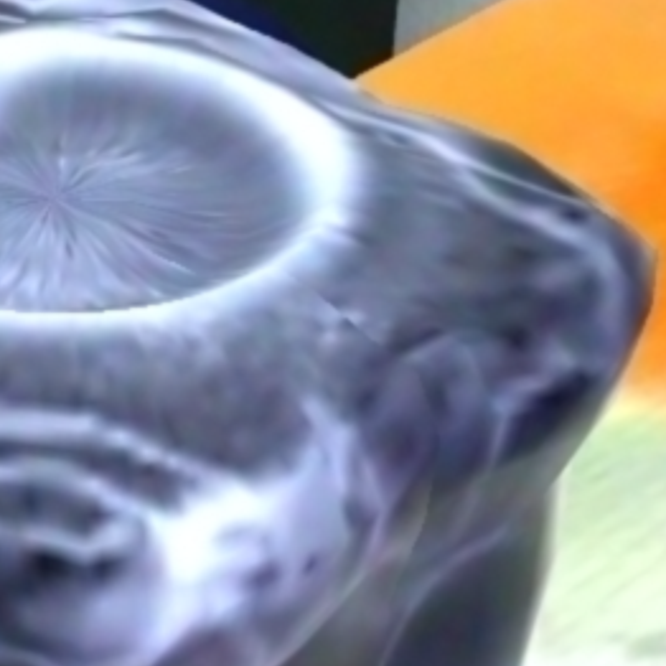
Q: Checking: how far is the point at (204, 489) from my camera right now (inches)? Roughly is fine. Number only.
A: 10
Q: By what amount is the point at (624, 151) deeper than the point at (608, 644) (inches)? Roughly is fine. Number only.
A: 4
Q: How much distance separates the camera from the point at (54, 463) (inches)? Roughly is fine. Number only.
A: 10
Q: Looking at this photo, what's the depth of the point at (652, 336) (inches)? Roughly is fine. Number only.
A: 18
